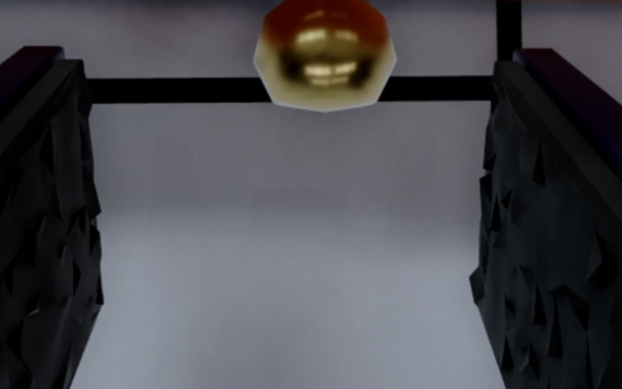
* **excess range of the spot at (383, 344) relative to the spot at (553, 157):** 0.060 m
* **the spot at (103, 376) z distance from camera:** 0.124 m
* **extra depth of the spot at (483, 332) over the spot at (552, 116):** 0.055 m
